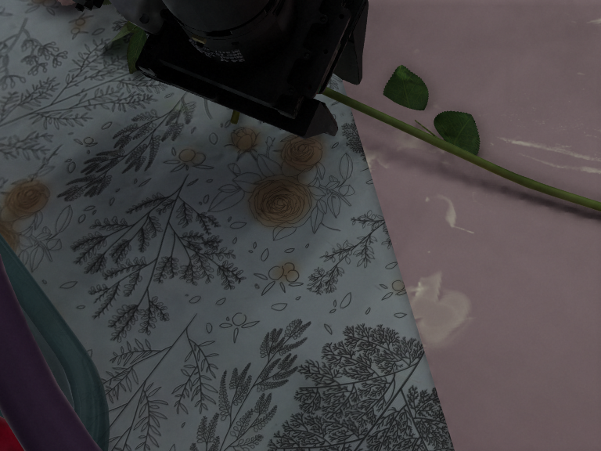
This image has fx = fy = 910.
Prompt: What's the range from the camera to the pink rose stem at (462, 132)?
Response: 58.3 cm

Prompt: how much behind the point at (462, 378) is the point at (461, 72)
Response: 12.4 cm

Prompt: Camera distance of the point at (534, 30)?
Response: 64.0 cm

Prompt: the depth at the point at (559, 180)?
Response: 56.8 cm

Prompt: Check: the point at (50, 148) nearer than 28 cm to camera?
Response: no

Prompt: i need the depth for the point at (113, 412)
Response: 49.5 cm

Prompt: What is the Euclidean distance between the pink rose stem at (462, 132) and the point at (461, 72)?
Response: 5.9 cm

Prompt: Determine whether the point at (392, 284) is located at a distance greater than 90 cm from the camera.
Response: no

